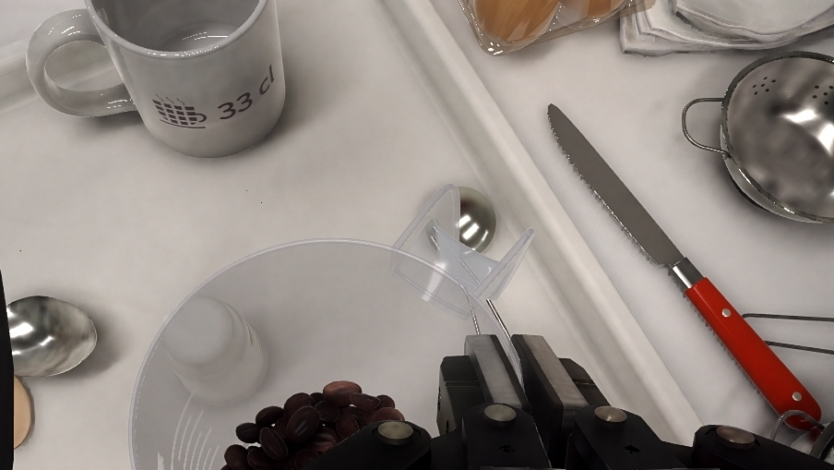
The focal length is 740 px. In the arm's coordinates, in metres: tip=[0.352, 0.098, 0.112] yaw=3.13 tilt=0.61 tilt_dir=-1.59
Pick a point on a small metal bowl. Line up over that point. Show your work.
Small metal bowl: pixel (768, 162)
Where the gripper would land: (413, 444)
Gap right in the image ≈ 0.195 m
Gap up in the image ≈ 0.151 m
Image right, in the arm's axes = (cos(yaw), sin(yaw)) = (cos(3.13), sin(3.13)) = (-1.000, 0.012)
Image up, in the arm's axes = (-sin(yaw), cos(yaw)) = (-0.012, -1.000)
Move = gap right × image right + gap up × image up = 0.195 × (-1.000, 0.012) + 0.151 × (-0.012, -1.000) = (-0.197, -0.149) m
New position = tip + move = (0.352, 0.098) + (-0.197, -0.149) = (0.155, -0.051) m
Distance to move = √((-0.197)² + (-0.149)²) = 0.247 m
Already lined up (within 0.02 m)? 0.247 ≥ 0.02, so no
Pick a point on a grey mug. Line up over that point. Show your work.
Grey mug: pixel (208, 103)
Where the gripper would land: (413, 444)
Gap right in the image ≈ -0.100 m
Gap up in the image ≈ 0.148 m
Image right, in the arm's axes = (cos(yaw), sin(yaw)) = (cos(3.13), sin(3.13)) = (-1.000, 0.012)
Image up, in the arm's axes = (-sin(yaw), cos(yaw)) = (-0.012, -1.000)
Move = gap right × image right + gap up × image up = -0.100 × (-1.000, 0.012) + 0.148 × (-0.012, -1.000) = (0.098, -0.149) m
New position = tip + move = (0.352, 0.098) + (0.098, -0.149) = (0.450, -0.051) m
Distance to move = √(0.098² + (-0.149)²) = 0.178 m
Already lined up (within 0.02 m)? 0.178 ≥ 0.02, so no
